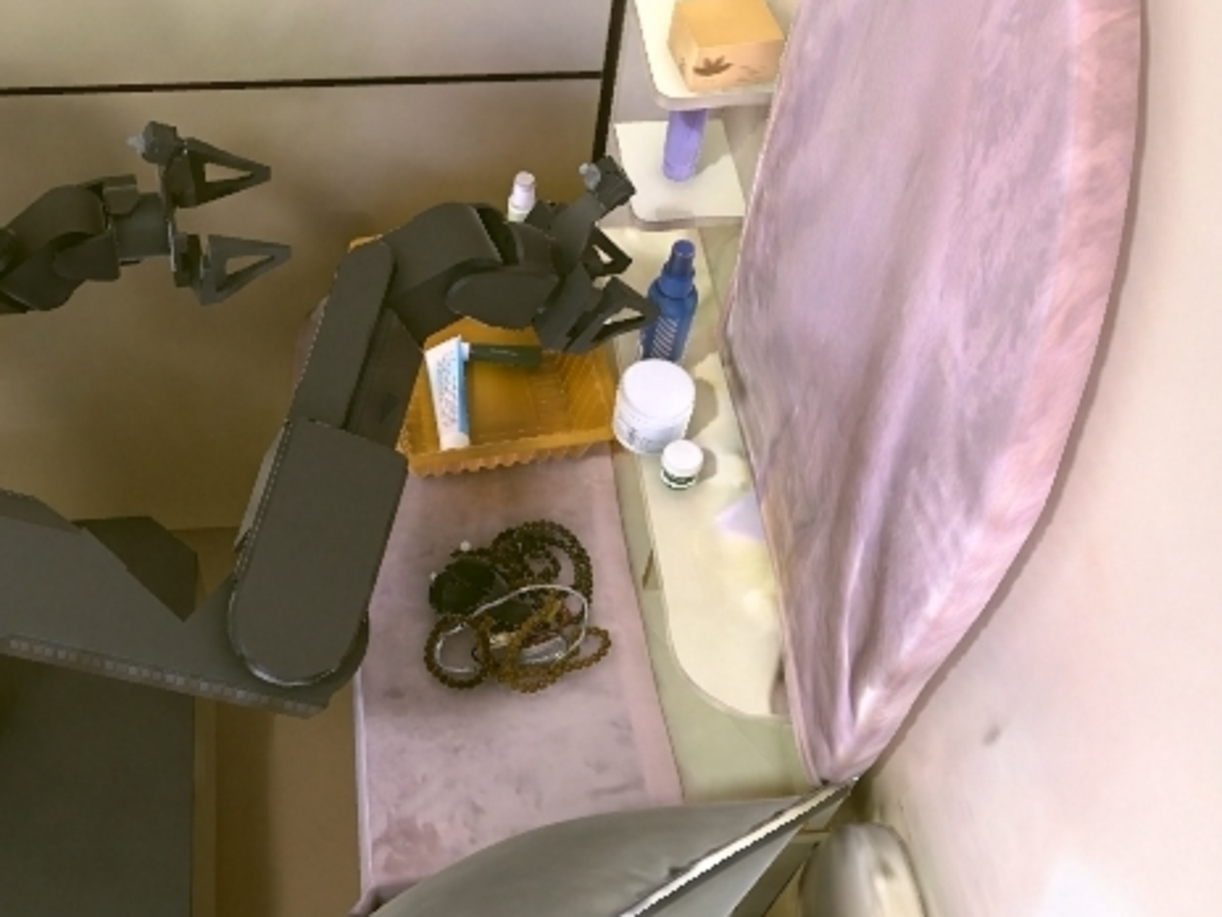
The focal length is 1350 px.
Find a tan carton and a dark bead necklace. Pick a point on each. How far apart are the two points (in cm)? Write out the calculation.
Tan carton: at (730, 51), depth ≈ 96.6 cm
Dark bead necklace: at (517, 544), depth ≈ 116.3 cm
Gap in the image plane ≈ 39.0 cm
Depth gap = 116.3 − 96.6 = 19.7 cm
Distance = √(gap in the image plane² + depth gap²) = √(39.0² + 19.7²) = 43.7 cm
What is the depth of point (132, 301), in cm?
162.1
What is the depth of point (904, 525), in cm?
76.8
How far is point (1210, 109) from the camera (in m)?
0.56
